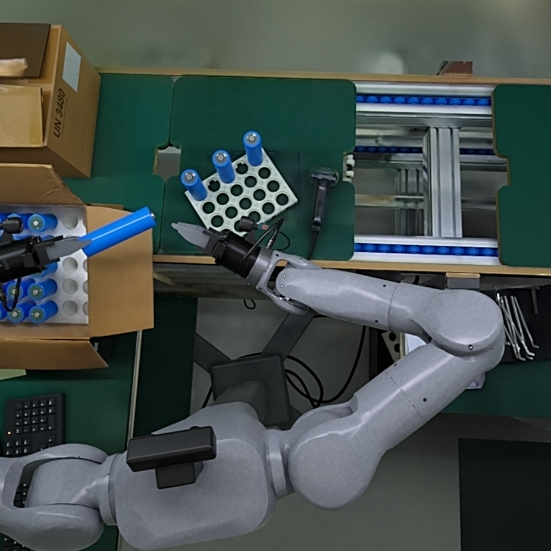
- Report the depth value at the black barcode scanner @ <327, 176>. Give it in metres. Leave out the unit.
= 1.16
- Report the depth value at the blue cylindrical battery @ <128, 225>. Give it in metres. Leave out the unit.
= 0.87
- Report the depth value at the white battery holder tray @ <221, 212>. Give it in metres. Leave out the unit.
= 1.21
- Report the depth value at pixel <537, 87>. Give it in metres. Leave out the unit.
= 1.25
- Report the depth value at pixel <414, 178>. Give it in metres. Leave out the unit.
= 1.72
